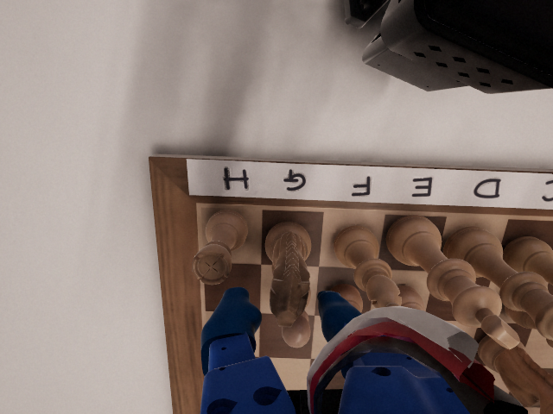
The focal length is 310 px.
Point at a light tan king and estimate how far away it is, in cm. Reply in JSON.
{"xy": [479, 304], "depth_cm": 12.6}
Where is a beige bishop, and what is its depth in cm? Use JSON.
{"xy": [359, 245], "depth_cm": 18.4}
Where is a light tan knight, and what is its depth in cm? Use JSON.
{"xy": [282, 244], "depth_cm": 17.5}
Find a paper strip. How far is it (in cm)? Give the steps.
Position in the image: (354, 188)
Endpoints: (369, 202), (370, 166)
Span in pixels = sqrt((370 - 369)**2 + (202 - 166)**2) = 36 px
True span ~ 2.3 cm
Distance from the camera = focal length * true span / span in pixels = 310 * 2.3 / 36 = 19.8 cm
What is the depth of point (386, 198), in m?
0.192
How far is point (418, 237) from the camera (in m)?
0.180
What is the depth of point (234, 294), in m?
0.133
